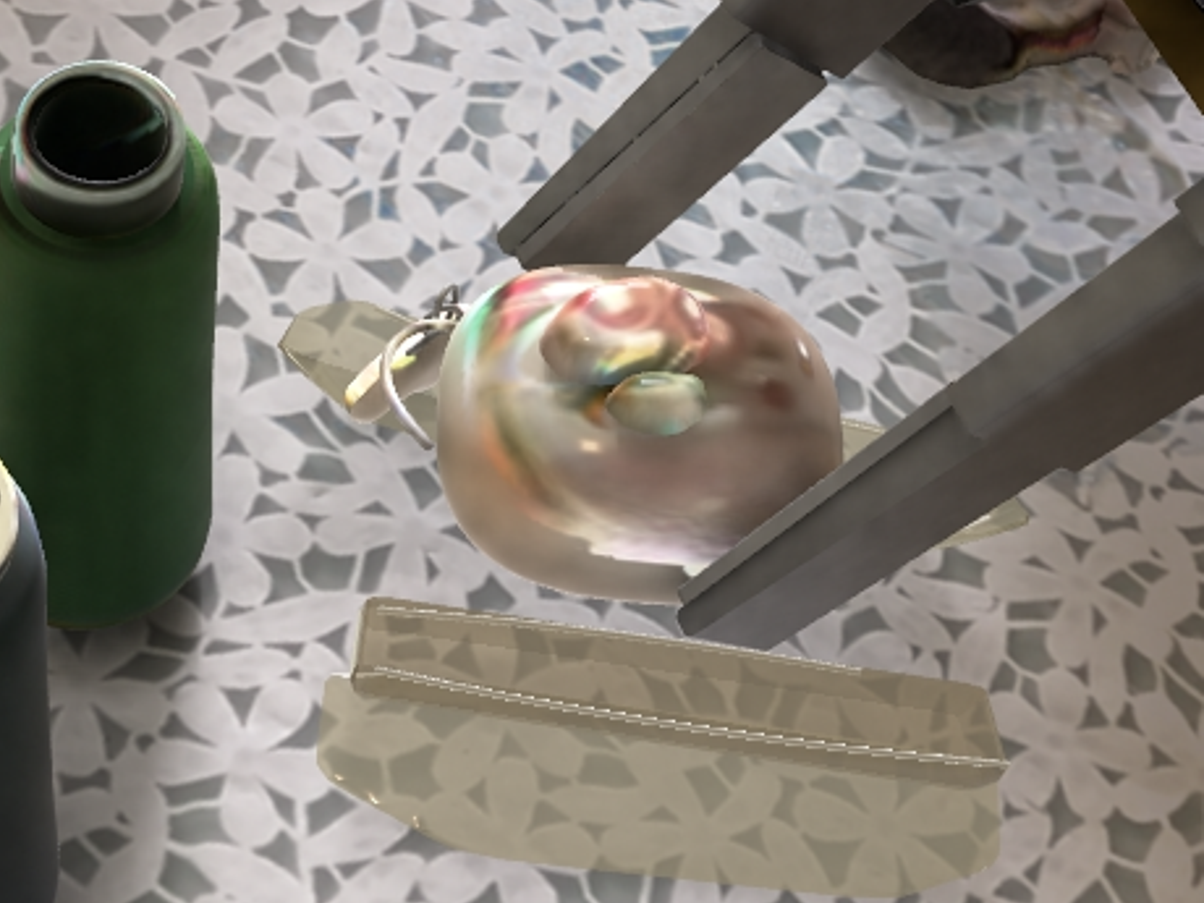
Which one is closer to the lens, the translucent plastic case or the rounded pinkish trinket, in this image? rounded pinkish trinket
Measure the width of the translucent plastic case from the image. Give it in cm. 4.4
Roughly how long would you say the translucent plastic case is? Give it in cm. 12.9
